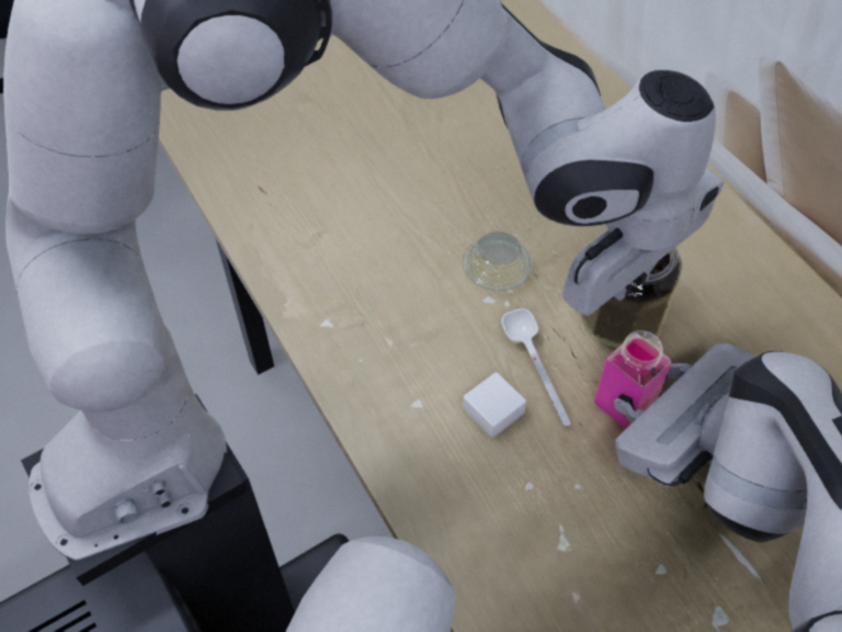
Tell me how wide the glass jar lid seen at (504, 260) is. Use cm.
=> approximately 9 centimeters
